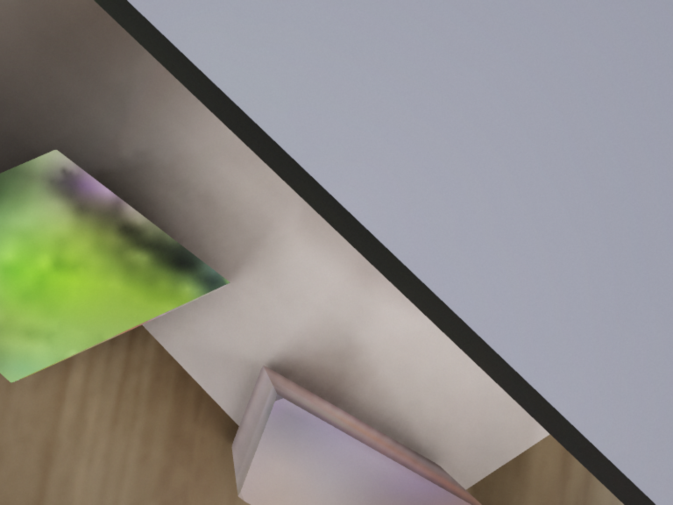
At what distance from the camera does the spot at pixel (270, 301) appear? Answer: Approx. 35.8 centimetres.
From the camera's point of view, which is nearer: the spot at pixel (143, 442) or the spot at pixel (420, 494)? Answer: The spot at pixel (420, 494).
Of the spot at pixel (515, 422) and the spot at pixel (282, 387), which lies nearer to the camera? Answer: The spot at pixel (282, 387).
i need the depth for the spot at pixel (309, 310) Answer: Approx. 36.0 centimetres.
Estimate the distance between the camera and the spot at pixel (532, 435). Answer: Approx. 37.3 centimetres.
